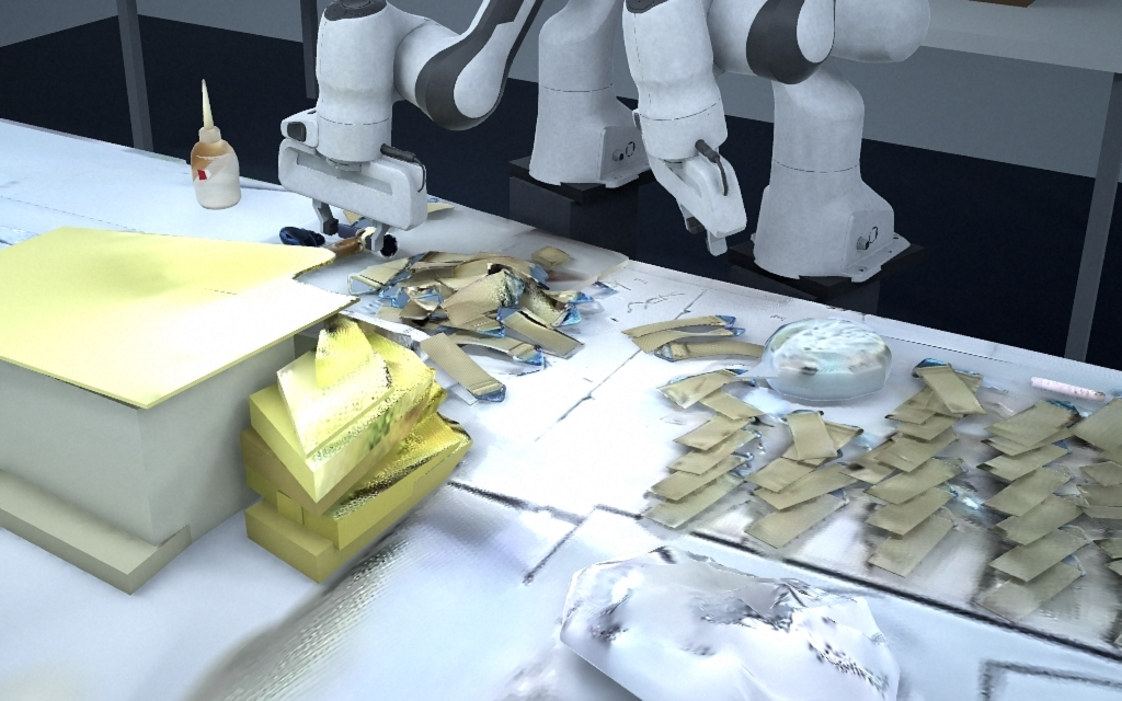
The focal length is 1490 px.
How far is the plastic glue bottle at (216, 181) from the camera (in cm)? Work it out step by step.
Real span ≈ 9.5 cm
Endpoints: (212, 143), (219, 210)
Apparent span = √((219 − 212)² + (210 − 143)²) = 67 px
Depth = focal length × real span ÷ apparent span = 1490 × 9.5 ÷ 67 = 211.3 cm
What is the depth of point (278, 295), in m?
1.470
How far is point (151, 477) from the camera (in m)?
1.296
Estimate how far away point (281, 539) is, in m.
1.329
